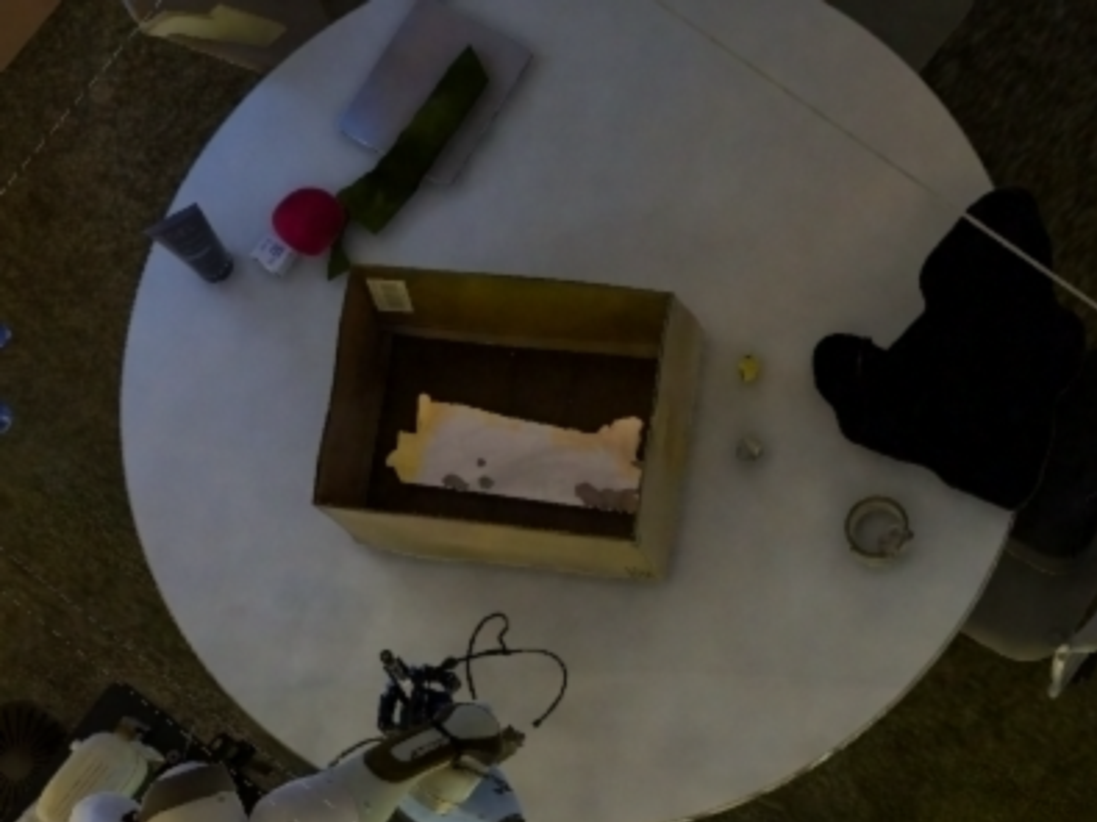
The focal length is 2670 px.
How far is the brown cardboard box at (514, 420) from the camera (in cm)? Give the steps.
True size ≈ 50.4 cm
Edge pixels: (330, 397), (685, 442)
Apparent size = √((685 - 330)² + (442 - 397)²) = 358 px
Depth = focal length · true size / apparent size = 2670 · 50.4 / 358 = 375.9 cm
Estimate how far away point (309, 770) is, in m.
4.63
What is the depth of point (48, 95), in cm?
489.7
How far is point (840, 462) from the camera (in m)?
3.92
